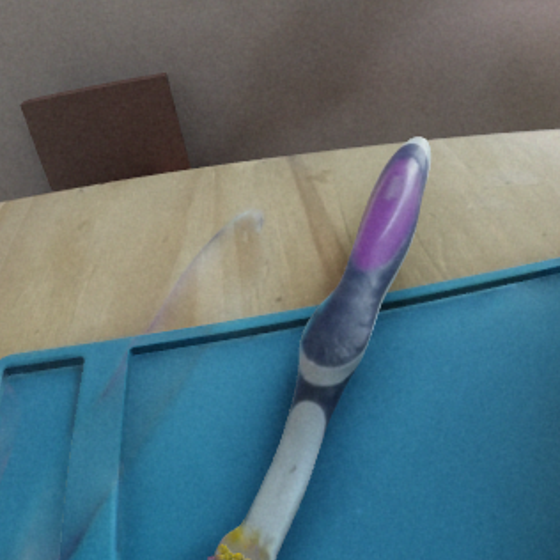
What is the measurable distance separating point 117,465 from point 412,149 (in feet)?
0.468

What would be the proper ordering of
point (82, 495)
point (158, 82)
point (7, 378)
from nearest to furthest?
1. point (82, 495)
2. point (7, 378)
3. point (158, 82)

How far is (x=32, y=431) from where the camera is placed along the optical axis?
0.124 metres

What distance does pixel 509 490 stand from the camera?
0.321ft

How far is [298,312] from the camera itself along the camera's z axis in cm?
14.7

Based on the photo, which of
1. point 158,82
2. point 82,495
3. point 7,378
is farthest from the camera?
point 158,82

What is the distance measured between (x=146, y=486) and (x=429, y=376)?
0.071 meters

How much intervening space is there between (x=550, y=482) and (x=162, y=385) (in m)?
0.095

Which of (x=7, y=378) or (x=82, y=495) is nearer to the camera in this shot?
(x=82, y=495)

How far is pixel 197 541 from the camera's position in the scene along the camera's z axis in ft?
0.323

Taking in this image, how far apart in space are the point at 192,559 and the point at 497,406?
0.075 metres

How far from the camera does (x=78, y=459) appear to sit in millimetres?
113

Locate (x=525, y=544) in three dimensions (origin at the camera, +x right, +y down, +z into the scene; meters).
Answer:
(0.046, 0.052, 0.087)

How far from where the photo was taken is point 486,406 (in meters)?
0.116

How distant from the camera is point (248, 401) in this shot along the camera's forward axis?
0.127m

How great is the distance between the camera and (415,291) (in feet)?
0.487

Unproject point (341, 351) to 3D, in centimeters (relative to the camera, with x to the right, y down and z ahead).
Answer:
(1.3, 1.6, 11.8)

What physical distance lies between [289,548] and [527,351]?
0.254 feet

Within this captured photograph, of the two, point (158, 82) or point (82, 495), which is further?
point (158, 82)

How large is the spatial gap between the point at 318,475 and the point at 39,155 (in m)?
0.516

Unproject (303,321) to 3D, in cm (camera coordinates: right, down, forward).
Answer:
(0.6, 1.1, 14.5)

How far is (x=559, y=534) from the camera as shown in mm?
87
